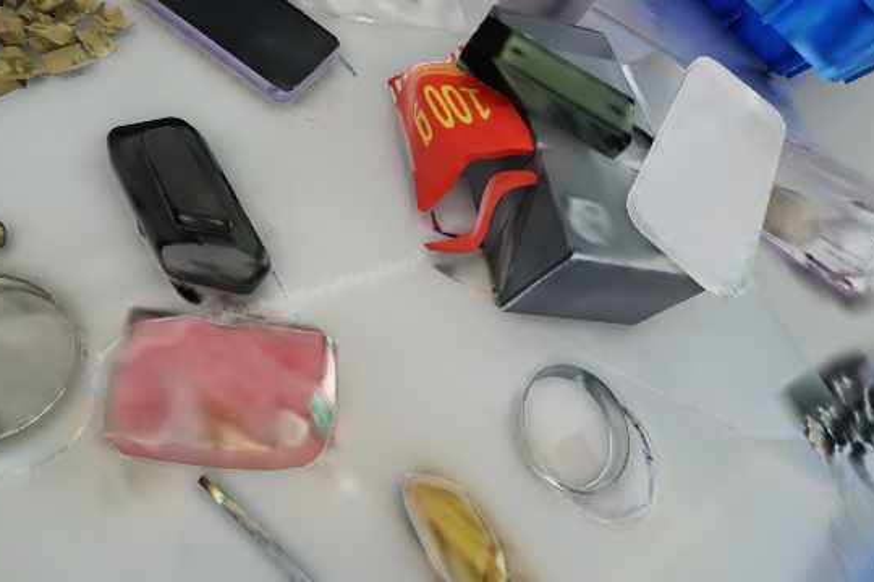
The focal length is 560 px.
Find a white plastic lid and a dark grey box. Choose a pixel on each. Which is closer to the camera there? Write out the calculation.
White plastic lid: pixel (725, 146), depth ≈ 38.0 cm
Dark grey box: pixel (575, 270), depth ≈ 31.3 cm
Comparison: 31.3 < 38.0
Closer: dark grey box
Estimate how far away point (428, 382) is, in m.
0.328
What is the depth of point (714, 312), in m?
0.441
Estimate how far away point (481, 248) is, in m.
0.384
